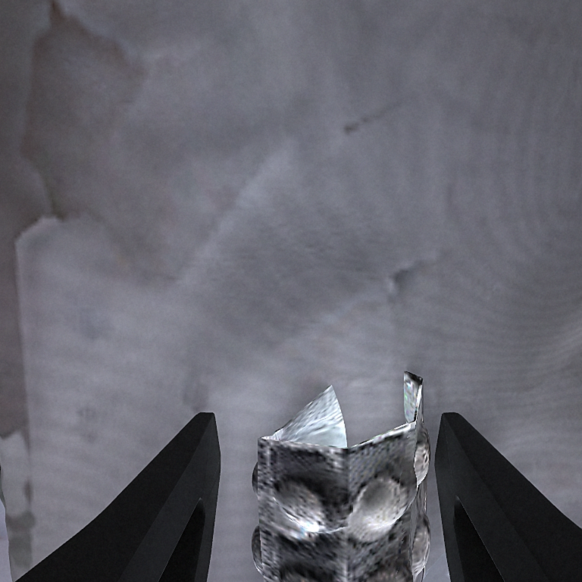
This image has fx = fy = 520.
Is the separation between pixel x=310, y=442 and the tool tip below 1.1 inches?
yes
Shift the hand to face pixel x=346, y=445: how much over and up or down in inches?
0.2 inches right; 0.5 inches down
